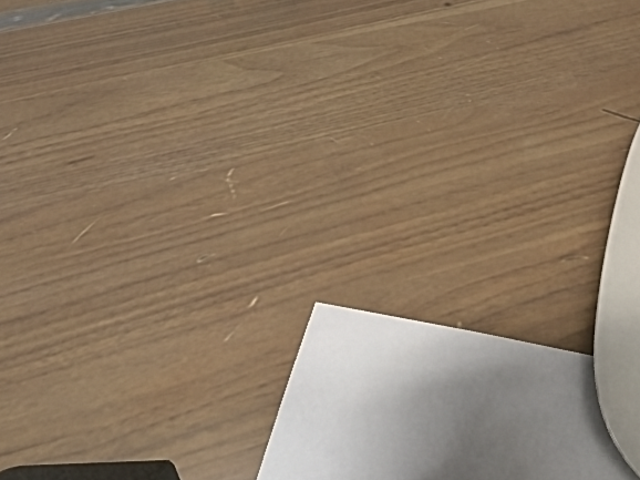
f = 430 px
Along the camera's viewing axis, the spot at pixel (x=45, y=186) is 10.7 inches out.
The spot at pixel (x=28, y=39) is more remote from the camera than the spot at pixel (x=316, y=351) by 5.9 inches.
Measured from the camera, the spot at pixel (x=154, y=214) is 9.8 inches away.
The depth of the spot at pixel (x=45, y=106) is 12.0 inches.
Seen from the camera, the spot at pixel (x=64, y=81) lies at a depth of 12.3 inches.
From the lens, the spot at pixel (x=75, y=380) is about 8.4 inches away.
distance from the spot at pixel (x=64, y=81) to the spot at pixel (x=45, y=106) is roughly 0.8 inches
